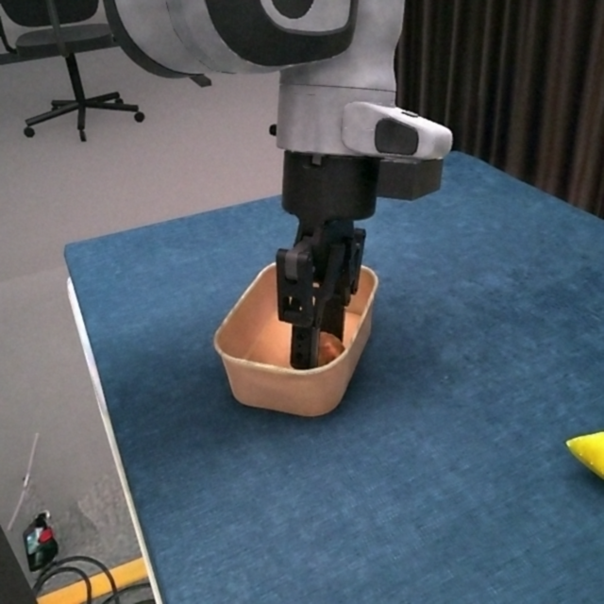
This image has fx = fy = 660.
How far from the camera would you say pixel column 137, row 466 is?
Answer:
51.2cm.
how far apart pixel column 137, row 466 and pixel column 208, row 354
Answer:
14.4cm.
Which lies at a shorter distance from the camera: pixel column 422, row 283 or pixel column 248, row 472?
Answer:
Pixel column 248, row 472.
